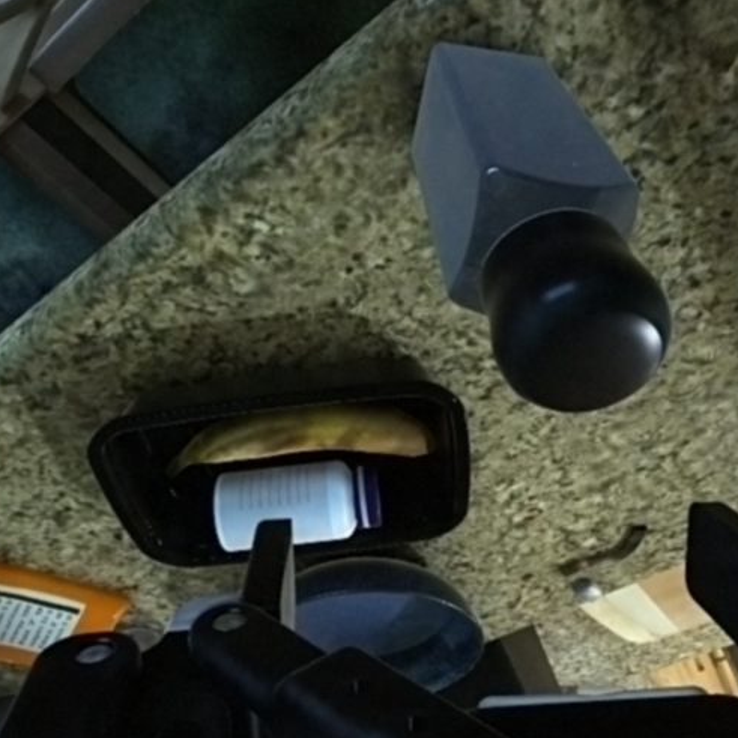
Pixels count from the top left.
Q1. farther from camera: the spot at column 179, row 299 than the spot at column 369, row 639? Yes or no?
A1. No.

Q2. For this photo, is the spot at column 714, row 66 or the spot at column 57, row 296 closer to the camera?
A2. The spot at column 714, row 66.

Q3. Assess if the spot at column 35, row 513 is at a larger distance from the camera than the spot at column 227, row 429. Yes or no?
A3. Yes.

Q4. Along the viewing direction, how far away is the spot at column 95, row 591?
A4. About 55.4 cm.

